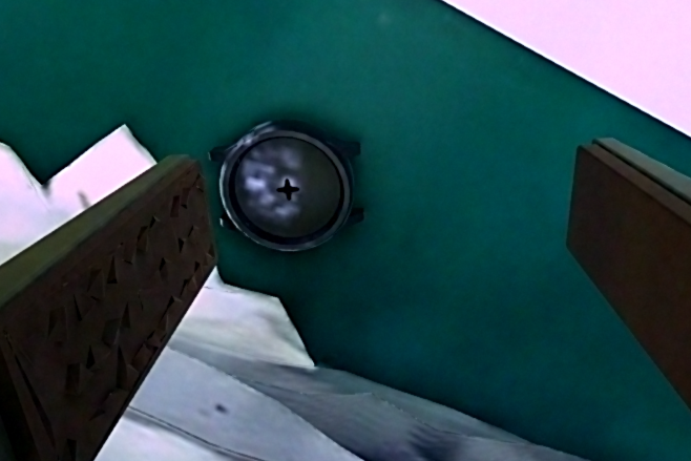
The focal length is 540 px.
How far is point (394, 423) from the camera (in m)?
0.209
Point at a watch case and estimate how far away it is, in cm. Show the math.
Position in the image: (260, 214)
Opposite edges: (220, 188), (353, 181)
Apparent size = sqrt((353 - 220)^2 + (188 - 181)^2) = 133 px
Real size ≈ 4.8 cm
Depth = focal length * real size / apparent size = 540 * 4.8 / 133 = 19.5 cm
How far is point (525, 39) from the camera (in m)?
0.185
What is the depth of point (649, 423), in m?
0.270
